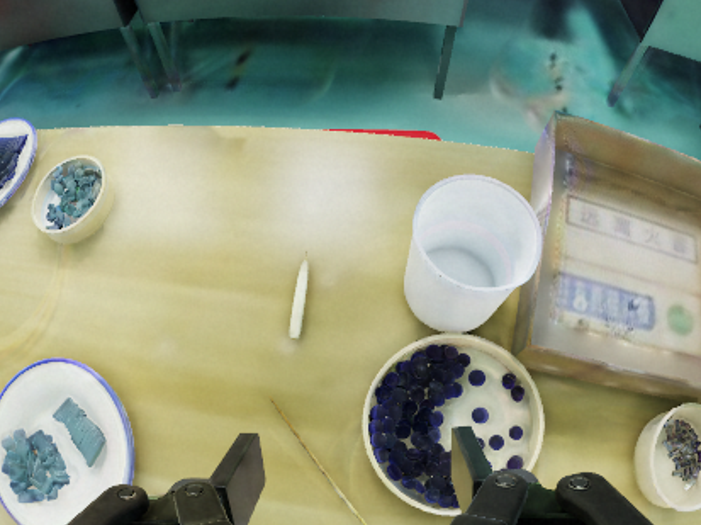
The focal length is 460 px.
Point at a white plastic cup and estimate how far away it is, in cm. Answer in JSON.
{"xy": [474, 250], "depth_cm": 51.4}
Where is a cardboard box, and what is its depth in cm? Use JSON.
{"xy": [642, 235], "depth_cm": 52.9}
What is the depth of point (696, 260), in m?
0.51
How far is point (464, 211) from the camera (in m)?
0.46
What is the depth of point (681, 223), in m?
0.54
